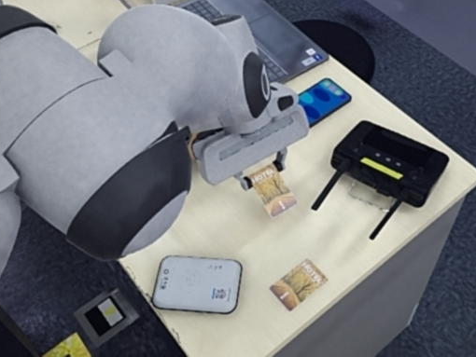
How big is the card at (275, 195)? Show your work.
Real size ≈ 8.4 cm
Edge pixels: (259, 169), (285, 211)
Size in pixels = √((285 − 259)² + (211 − 169)²) = 49 px
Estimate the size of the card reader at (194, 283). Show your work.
Real size ≈ 13.3 cm
Edge pixels: (155, 281), (239, 287)
Size in pixels = √((239 − 155)² + (287 − 281)²) = 84 px
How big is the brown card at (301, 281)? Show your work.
Real size ≈ 8.4 cm
Edge pixels: (279, 300), (318, 268)
Size in pixels = √((318 − 279)² + (300 − 268)²) = 50 px
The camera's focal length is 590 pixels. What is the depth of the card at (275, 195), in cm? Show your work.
Distance = focal length × real size ÷ size in pixels = 590 × 8.4 ÷ 49 = 101.1 cm
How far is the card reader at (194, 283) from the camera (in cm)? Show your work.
Distance = focal length × real size ÷ size in pixels = 590 × 13.3 ÷ 84 = 93.4 cm
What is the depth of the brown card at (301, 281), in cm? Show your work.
Distance = focal length × real size ÷ size in pixels = 590 × 8.4 ÷ 50 = 99.1 cm
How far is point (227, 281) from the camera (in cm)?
92.8
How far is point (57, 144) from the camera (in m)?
0.394
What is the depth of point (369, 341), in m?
1.415
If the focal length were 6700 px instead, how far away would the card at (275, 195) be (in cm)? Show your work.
Distance = focal length × real size ÷ size in pixels = 6700 × 8.4 ÷ 49 = 1148.6 cm
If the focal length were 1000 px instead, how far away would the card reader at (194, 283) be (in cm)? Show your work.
Distance = focal length × real size ÷ size in pixels = 1000 × 13.3 ÷ 84 = 158.3 cm
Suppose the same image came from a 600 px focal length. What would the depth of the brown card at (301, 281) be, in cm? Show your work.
Distance = focal length × real size ÷ size in pixels = 600 × 8.4 ÷ 50 = 100.8 cm
